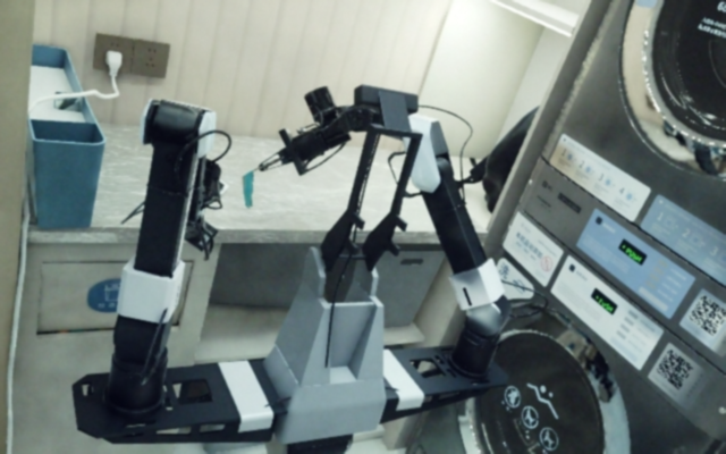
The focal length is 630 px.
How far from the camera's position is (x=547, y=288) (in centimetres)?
152.3

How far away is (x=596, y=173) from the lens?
1.409m

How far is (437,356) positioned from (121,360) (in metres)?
0.655

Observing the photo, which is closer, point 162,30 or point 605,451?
point 605,451

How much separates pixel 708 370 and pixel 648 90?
568mm

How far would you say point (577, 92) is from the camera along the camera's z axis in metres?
1.465

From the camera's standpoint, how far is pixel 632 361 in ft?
4.335

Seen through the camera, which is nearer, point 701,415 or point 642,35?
point 701,415

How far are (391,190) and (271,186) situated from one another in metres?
0.374

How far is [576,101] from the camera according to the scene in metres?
1.466

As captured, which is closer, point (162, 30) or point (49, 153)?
point (49, 153)

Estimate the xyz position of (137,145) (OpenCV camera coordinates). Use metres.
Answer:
(-0.556, -0.200, 1.555)

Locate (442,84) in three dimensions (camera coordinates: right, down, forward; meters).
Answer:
(0.257, -0.458, 2.027)

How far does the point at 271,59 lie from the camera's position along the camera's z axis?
172.3 centimetres

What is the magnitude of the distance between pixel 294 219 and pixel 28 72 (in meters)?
0.637

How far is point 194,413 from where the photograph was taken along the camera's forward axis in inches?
38.61

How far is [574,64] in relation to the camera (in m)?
1.536
